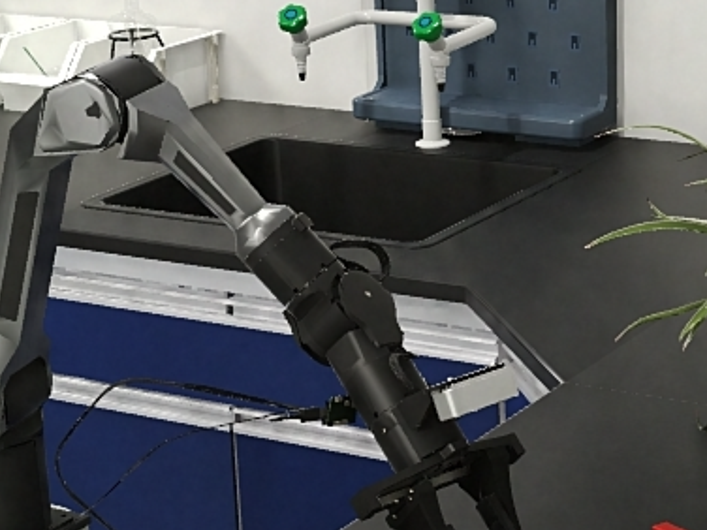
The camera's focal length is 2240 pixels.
Which is farther out, the point at [566, 296] or the point at [179, 55]?

The point at [179, 55]

Of the point at [232, 265] and the point at [239, 108], which is a longer way from the camera?

The point at [239, 108]

Checking: how far is the point at [529, 168] from the point at [239, 108]?

0.62m

